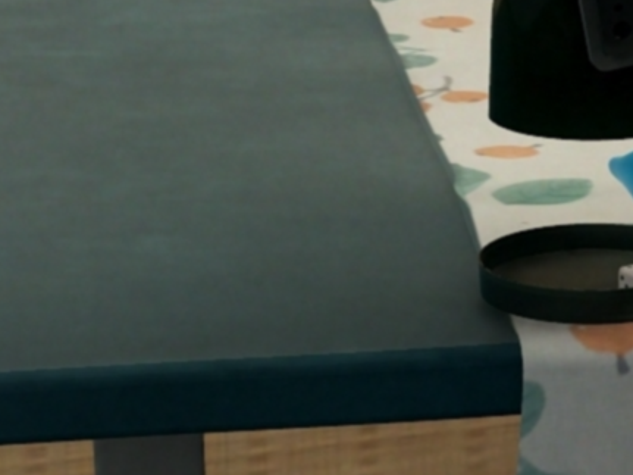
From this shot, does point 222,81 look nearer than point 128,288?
No

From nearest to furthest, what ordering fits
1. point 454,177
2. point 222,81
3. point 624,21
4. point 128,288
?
point 624,21
point 128,288
point 454,177
point 222,81

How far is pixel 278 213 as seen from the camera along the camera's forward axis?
1.366 m

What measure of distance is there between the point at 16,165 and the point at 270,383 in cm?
28.6

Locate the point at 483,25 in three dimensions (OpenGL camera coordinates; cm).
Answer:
(8.2, 10.3, -167.1)

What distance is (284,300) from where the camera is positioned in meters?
1.259

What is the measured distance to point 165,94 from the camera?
1.556 metres

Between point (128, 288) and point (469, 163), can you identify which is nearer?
point (128, 288)

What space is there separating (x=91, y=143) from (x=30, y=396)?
304 millimetres

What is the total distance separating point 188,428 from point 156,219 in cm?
18.2

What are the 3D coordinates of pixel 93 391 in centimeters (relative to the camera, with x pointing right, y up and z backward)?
(-7.8, -5.4, -119.1)

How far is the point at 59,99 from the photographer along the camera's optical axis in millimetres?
1553

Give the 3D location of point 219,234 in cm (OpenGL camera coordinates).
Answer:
(-3.8, 0.1, -134.2)

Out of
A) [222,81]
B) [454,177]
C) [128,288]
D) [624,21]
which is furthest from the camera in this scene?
[222,81]

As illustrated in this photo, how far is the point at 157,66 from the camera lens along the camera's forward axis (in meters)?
1.607

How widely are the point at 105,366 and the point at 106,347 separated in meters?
0.020

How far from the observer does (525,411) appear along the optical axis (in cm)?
120.3

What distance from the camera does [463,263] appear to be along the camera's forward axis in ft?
4.259

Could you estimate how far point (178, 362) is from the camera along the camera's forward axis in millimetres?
1196

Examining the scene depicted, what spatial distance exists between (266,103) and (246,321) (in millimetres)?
312

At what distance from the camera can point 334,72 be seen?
1588 millimetres

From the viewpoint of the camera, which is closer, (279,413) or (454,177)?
(279,413)

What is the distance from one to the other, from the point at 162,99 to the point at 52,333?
1.092 ft
